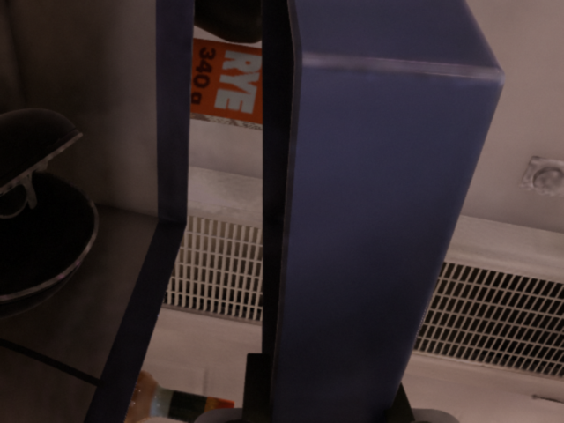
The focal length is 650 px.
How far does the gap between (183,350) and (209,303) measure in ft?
1.375

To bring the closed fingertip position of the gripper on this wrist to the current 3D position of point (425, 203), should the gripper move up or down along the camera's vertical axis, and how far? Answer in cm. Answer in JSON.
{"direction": "up", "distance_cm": 5.3}

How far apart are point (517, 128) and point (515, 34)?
21.6 centimetres

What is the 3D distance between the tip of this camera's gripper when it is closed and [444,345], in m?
1.526

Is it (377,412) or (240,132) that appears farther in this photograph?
(240,132)

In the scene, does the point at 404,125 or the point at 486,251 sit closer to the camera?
the point at 404,125

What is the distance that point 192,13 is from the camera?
0.389 metres

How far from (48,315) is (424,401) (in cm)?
181.3

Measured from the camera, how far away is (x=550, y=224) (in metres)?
1.541

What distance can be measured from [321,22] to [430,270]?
0.053m

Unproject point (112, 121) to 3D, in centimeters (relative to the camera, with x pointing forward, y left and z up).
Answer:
(45.1, 11.8, 6.3)

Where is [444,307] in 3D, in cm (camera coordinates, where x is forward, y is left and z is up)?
(154.8, -38.7, -23.0)

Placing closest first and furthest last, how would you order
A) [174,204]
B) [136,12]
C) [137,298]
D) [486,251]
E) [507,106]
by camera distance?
1. [136,12]
2. [137,298]
3. [174,204]
4. [507,106]
5. [486,251]

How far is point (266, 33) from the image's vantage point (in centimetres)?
38.7

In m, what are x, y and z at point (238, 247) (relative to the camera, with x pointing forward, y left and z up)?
(1.537, 0.103, -0.084)

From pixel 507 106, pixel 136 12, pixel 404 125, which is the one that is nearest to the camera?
pixel 404 125

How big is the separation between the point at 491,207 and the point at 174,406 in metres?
1.145

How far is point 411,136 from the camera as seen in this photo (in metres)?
0.101

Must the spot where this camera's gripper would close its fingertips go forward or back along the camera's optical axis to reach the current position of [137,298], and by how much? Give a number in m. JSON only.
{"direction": "forward", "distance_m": 0.255}

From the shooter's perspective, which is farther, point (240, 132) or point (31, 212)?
point (240, 132)

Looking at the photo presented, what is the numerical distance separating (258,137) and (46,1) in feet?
3.589

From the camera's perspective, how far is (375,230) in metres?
0.115

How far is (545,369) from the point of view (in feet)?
5.475

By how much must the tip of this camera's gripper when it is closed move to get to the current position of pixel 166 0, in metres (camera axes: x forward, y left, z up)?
(0.190, 0.080, 0.176)

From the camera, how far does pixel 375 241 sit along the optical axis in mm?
118

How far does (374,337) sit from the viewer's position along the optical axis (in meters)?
0.139

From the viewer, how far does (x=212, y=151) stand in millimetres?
1526
